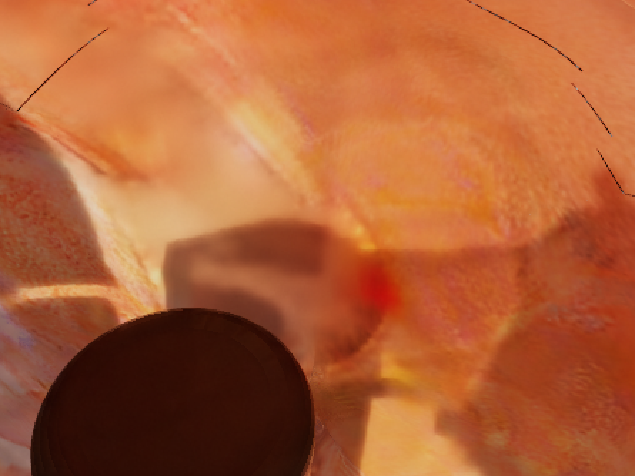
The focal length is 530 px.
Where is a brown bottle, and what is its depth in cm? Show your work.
Position in the image: (229, 423)
Opposite edges: (29, 463), (312, 463)
Span in the image = 312 - 29 = 283 px
Real span ≈ 4.5 cm
Depth = focal length * real span / span in the image = 530 * 4.5 / 283 = 8.4 cm
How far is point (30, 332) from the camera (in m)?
0.14
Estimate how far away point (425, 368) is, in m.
0.12
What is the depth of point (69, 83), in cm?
10.0
